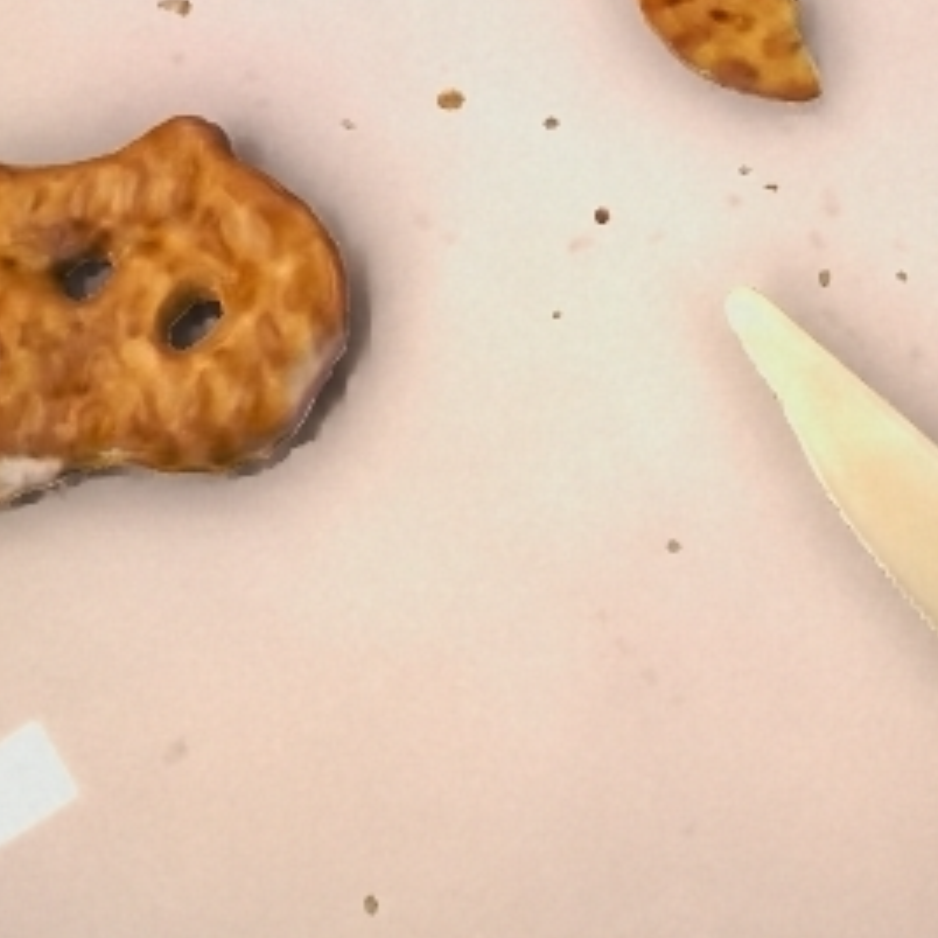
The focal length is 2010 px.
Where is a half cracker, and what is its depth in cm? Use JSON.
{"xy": [768, 54], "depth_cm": 24.0}
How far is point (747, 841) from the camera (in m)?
0.223
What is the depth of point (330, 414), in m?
0.237
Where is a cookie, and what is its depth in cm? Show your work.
Position in the image: (239, 383)
Edge pixels: (63, 164), (107, 465)
Apparent size = sqrt((107 - 63)^2 + (465 - 164)^2) = 304 px
Physical size ≈ 3.6 cm
Depth = focal length * physical size / apparent size = 2010 * 3.6 / 304 = 23.8 cm
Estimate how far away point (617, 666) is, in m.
0.228
